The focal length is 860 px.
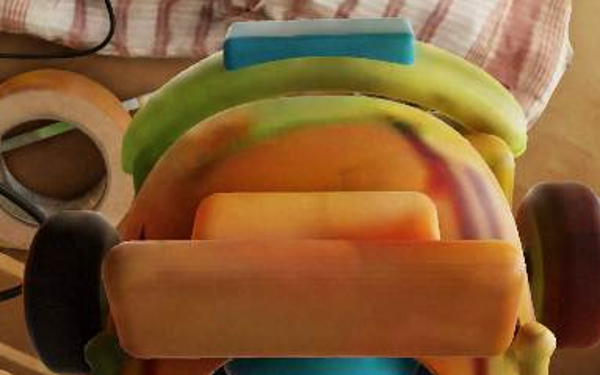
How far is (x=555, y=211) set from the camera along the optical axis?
138 millimetres

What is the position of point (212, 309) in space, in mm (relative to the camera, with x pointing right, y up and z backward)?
(-10, -13, -94)

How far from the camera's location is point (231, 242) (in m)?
0.093

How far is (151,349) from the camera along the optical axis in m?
0.098

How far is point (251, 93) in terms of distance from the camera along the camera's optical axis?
127mm

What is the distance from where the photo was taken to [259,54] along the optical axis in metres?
0.126

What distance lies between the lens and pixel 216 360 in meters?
0.112

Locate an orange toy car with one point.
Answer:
(350,349)

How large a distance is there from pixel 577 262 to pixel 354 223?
49 millimetres

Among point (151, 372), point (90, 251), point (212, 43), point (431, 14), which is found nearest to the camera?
point (151, 372)

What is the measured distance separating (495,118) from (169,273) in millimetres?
61

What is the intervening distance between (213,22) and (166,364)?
50.9 centimetres

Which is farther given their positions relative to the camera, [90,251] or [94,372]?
[90,251]

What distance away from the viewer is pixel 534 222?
0.141 m

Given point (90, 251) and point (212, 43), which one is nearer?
point (90, 251)

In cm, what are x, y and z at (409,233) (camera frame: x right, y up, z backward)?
(1.3, -0.5, -10.0)

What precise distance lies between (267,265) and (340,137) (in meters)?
0.024

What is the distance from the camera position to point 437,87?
0.127 m
